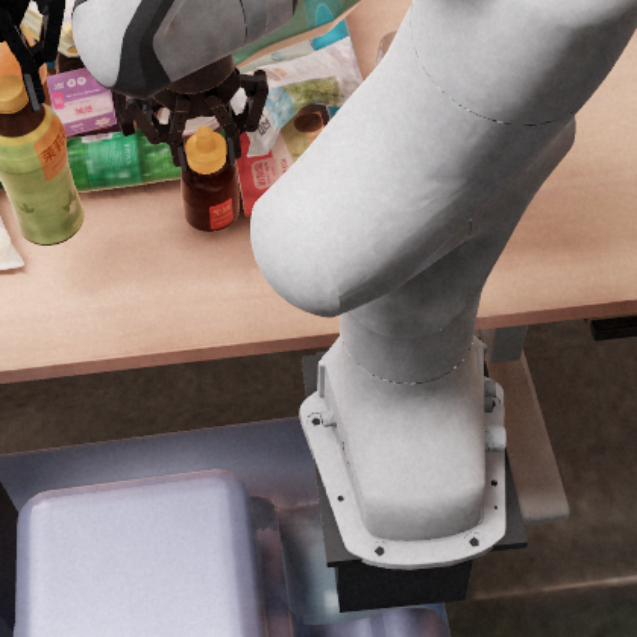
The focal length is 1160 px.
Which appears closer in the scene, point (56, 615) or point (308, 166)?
point (308, 166)

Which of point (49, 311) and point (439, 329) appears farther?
point (49, 311)

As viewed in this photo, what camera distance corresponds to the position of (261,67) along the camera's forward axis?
1.258 meters

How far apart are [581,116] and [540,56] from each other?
0.755 m

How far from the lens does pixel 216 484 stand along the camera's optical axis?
3.375 ft

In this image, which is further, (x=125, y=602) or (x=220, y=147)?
(x=220, y=147)

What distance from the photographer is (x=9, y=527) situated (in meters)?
1.320

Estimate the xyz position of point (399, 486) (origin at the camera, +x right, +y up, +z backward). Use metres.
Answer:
(0.066, -0.136, -0.974)

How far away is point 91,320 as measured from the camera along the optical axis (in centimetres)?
115.8

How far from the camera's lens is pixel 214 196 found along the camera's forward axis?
116.0 cm

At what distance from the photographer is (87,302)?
1.169 metres

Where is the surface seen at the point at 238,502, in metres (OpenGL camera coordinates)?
(-0.070, -0.160, -1.027)

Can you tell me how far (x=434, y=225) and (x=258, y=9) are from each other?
253mm

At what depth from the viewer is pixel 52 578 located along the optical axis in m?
0.986

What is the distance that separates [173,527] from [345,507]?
0.149m

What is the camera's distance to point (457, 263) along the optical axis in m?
0.860

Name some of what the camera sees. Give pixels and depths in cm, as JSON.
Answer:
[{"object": "green bottle", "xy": [40, 156], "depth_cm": 96.3}]

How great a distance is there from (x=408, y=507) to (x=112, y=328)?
358 mm
